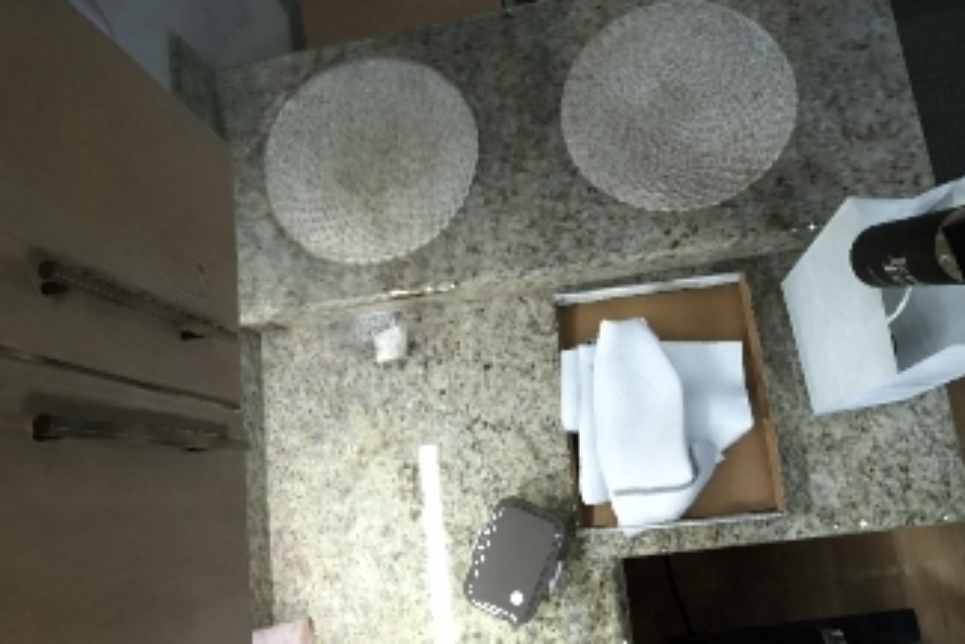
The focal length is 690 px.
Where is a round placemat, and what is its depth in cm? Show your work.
Location: (334, 191)
Edges: (262, 158), (477, 158)
Span in the image = 477 - 262 = 215 px
Actual span ≈ 39.2 cm
Distance from the camera = focal length * actual span / span in the image = 690 * 39.2 / 215 = 125.8 cm
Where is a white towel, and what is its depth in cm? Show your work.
Location: (651, 384)
Edges: (644, 323), (664, 521)
Span in the image = sqrt((664 - 644)^2 + (521 - 323)^2) = 199 px
Actual span ≈ 31.0 cm
Distance from the camera = focal length * actual span / span in the image = 690 * 31.0 / 199 = 107.5 cm
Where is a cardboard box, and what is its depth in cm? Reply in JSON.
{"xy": [758, 482], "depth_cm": 112.2}
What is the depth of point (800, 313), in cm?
111.0
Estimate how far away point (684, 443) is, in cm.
104.4
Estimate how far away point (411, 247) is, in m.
1.152
